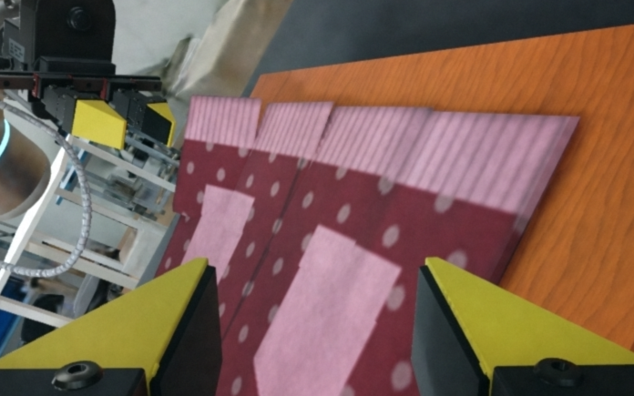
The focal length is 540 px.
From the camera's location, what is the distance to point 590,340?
0.196 feet

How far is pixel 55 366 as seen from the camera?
0.181ft

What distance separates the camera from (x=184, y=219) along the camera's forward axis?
0.384 metres

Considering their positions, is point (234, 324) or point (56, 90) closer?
point (234, 324)

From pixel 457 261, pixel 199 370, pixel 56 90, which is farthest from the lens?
pixel 56 90

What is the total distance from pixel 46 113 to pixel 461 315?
0.441 meters

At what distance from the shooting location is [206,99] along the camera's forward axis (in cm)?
37.1

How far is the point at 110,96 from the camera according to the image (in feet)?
1.413

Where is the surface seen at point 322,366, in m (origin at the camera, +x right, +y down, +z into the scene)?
(0.002, 0.061, 0.192)

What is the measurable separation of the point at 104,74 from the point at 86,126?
0.295ft

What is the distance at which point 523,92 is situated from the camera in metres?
0.177

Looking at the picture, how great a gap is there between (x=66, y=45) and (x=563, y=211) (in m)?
0.400

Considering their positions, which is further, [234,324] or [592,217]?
[234,324]

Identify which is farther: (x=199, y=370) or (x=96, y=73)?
(x=96, y=73)

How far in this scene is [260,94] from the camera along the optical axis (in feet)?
1.368

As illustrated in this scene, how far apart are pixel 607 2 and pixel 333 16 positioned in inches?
14.13

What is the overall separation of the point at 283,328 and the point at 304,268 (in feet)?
0.089

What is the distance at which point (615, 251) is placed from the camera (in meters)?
0.127

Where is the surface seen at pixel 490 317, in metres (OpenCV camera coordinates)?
(0.021, 0.015, 0.066)

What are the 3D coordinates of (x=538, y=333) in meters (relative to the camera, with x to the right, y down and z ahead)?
(0.025, 0.016, 0.062)

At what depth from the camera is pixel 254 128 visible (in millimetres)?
335

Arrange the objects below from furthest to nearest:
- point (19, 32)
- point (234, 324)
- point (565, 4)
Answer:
point (19, 32) → point (565, 4) → point (234, 324)

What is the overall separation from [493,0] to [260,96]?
0.179 meters
